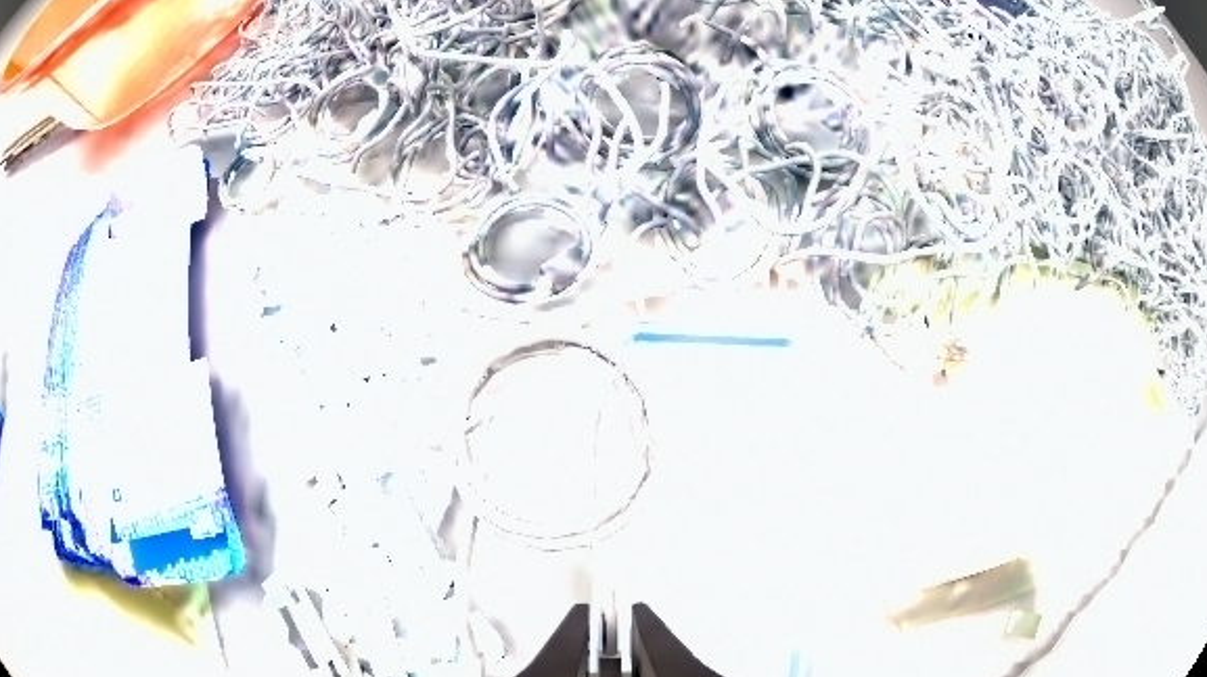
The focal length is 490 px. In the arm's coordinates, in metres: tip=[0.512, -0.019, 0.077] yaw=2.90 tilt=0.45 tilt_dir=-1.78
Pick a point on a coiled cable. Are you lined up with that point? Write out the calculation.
Coiled cable: at (586, 264)
Where the gripper would land: (609, 593)
Error right in the image ~ -0.008 m
Error up in the image ~ 0.110 m
Image right, in the arm's axes = (cos(yaw), sin(yaw)) = (cos(2.90), sin(2.90)) = (-0.971, 0.239)
Image up, in the arm's axes = (-sin(yaw), cos(yaw)) = (-0.239, -0.971)
Move = error right * image right + error up * image up = -0.008 * (-0.971, 0.239) + 0.110 * (-0.239, -0.971) = (-0.019, -0.109) m
Target = tip + move = (0.512, -0.019) + (-0.019, -0.109) = (0.493, -0.128) m
Length of the move = sqrt((-0.019)**2 + (-0.109)**2) = 0.111 m
Lined up (within 0.02 m)? 0.111 >= 0.02, so no
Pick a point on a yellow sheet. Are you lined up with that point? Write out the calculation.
Yellow sheet: at (1013, 410)
Where the gripper would land: (609, 593)
Error right in the image ~ 0.182 m
Error up in the image ~ 0.043 m
Image right, in the arm's axes = (cos(yaw), sin(yaw)) = (cos(2.90), sin(2.90)) = (-0.971, 0.239)
Image up, in the arm's axes = (-sin(yaw), cos(yaw)) = (-0.239, -0.971)
Move = error right * image right + error up * image up = 0.182 * (-0.971, 0.239) + 0.043 * (-0.239, -0.971) = (-0.187, 0.002) m
Target = tip + move = (0.512, -0.019) + (-0.187, 0.002) = (0.325, -0.017) m
Length of the move = sqrt((-0.187)**2 + 0.002**2) = 0.187 m
Lined up (within 0.02 m)? 0.187 >= 0.02, so no
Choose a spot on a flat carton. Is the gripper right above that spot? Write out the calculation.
Flat carton: at (157, 473)
Where the gripper would land: (609, 593)
Error right in the image ~ -0.181 m
Error up in the image ~ 0.013 m
Image right, in the arm's axes = (cos(yaw), sin(yaw)) = (cos(2.90), sin(2.90)) = (-0.971, 0.239)
Image up, in the arm's axes = (-sin(yaw), cos(yaw)) = (-0.239, -0.971)
Move = error right * image right + error up * image up = -0.181 * (-0.971, 0.239) + 0.013 * (-0.239, -0.971) = (0.173, -0.056) m
Target = tip + move = (0.512, -0.019) + (0.173, -0.056) = (0.685, -0.075) m
Length of the move = sqrt(0.173**2 + (-0.056)**2) = 0.182 m
Lined up (within 0.02 m)? 0.182 >= 0.02, so no
